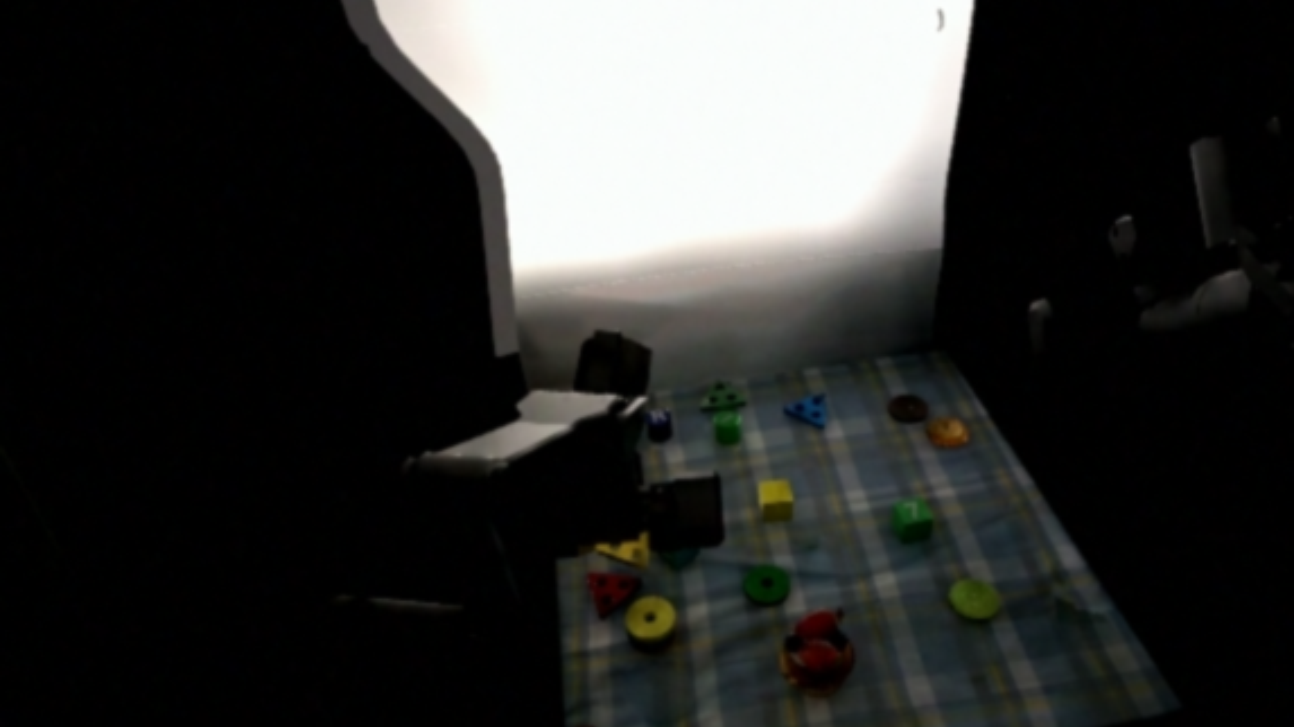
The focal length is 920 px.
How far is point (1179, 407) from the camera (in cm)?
126.8
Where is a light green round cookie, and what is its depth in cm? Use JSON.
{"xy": [985, 599], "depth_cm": 84.4}
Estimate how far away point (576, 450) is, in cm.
56.2
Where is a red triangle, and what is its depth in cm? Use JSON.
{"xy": [615, 603], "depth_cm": 85.5}
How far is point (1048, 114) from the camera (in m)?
1.13
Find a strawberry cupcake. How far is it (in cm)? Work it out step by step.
Position in the image: (832, 658)
Edges: (804, 616), (829, 697)
Size in pixels = sqrt((829 - 804)^2 + (697 - 616)^2) = 85 px
True size ≈ 7.4 cm
Depth = focal length * true size / size in pixels = 920 * 7.4 / 85 = 80.1 cm
